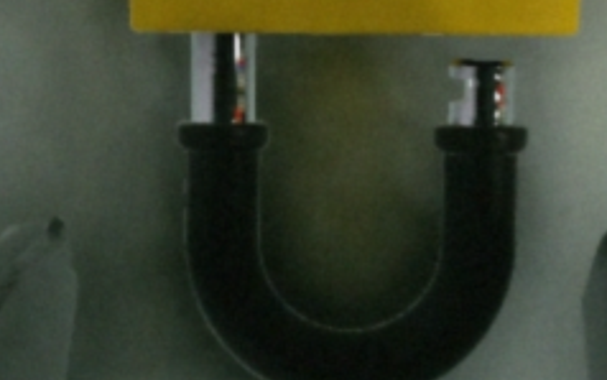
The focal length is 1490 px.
**Question:** distance from camera to point <552, 297>? [centimetres]
**Answer:** 16.3 centimeters

**Question:** Depth to point <304, 172>, please. [centimetres]
**Answer:** 16.3 centimeters

**Question:** Could you work out the distance between point <376, 266> and point <289, 95>? [centimetres]
**Answer:** 2.1 centimeters

